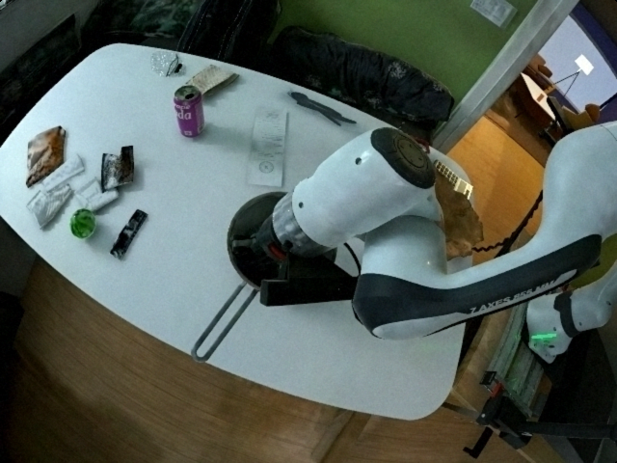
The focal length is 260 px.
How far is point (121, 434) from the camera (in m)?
0.756
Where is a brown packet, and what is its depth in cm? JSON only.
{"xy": [41, 160], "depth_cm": 42.9}
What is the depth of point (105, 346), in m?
0.907
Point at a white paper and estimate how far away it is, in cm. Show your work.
Position in the image: (261, 168)
Edge pixels: (250, 145), (284, 148)
Apparent span = sqrt((284 - 250)^2 + (148 - 145)^2) = 34 px
Real span ≈ 8.1 cm
Depth = focal length * real span / apparent span = 260 * 8.1 / 34 = 61.9 cm
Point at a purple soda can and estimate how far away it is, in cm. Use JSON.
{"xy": [191, 119], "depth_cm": 51.1}
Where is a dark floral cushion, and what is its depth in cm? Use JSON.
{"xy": [306, 49], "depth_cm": 93.0}
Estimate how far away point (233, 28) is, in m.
0.751
